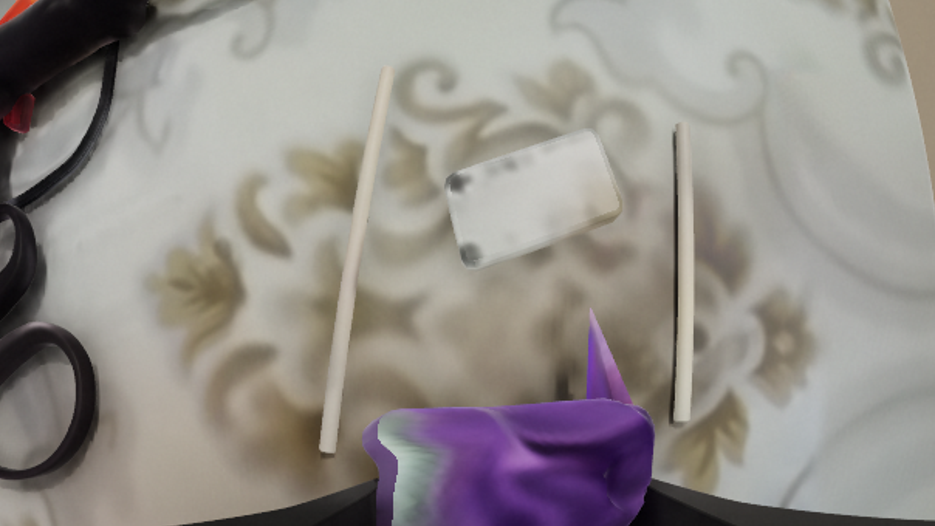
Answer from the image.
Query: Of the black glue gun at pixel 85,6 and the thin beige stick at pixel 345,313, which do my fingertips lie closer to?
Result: The thin beige stick.
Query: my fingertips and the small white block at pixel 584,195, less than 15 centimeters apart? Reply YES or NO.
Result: YES.
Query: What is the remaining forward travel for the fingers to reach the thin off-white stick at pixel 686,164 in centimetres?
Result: ~5.3 centimeters.
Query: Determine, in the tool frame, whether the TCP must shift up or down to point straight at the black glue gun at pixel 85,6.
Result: Up.
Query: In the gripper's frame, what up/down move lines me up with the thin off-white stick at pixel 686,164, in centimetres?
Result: 6.5 centimeters up.
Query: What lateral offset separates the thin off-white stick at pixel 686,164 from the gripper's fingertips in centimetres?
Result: 4.8 centimeters to the right.
